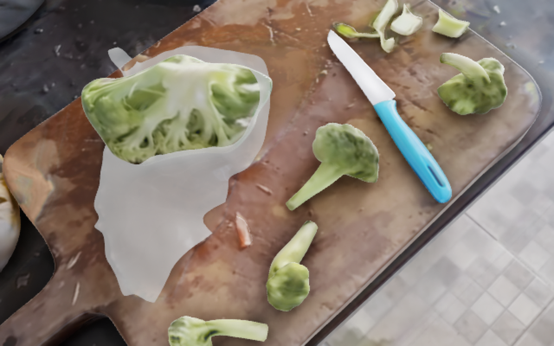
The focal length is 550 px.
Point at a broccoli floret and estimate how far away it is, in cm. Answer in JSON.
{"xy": [463, 89], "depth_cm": 42.9}
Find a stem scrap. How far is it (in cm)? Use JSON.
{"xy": [410, 24], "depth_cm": 48.4}
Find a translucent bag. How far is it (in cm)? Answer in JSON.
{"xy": [152, 239], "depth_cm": 40.8}
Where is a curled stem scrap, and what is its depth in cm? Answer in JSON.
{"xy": [381, 21], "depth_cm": 48.8}
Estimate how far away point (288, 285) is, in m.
0.367
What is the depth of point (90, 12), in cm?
55.0
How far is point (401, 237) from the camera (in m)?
0.409
